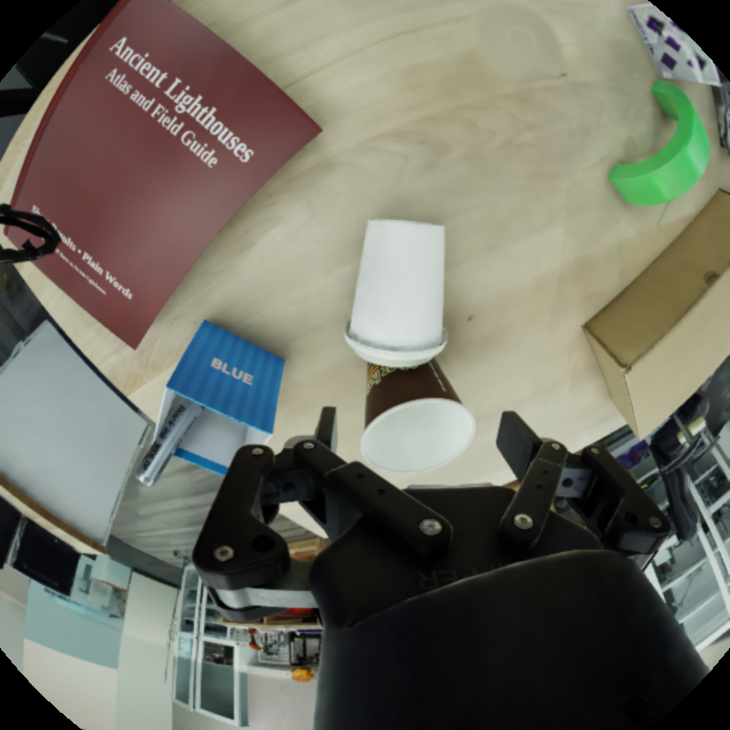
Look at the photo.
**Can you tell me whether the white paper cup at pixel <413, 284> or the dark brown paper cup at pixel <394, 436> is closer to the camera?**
The white paper cup is closer to the camera.

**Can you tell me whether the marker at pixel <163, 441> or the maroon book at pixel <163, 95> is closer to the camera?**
The maroon book is closer to the camera.

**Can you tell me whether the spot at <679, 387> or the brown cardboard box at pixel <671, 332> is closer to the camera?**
The brown cardboard box at pixel <671, 332> is closer to the camera.

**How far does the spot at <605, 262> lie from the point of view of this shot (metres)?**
Roughly 0.259 m.

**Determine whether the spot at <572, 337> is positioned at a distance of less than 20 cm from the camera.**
No

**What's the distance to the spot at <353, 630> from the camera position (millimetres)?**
I'd estimate 40 mm.

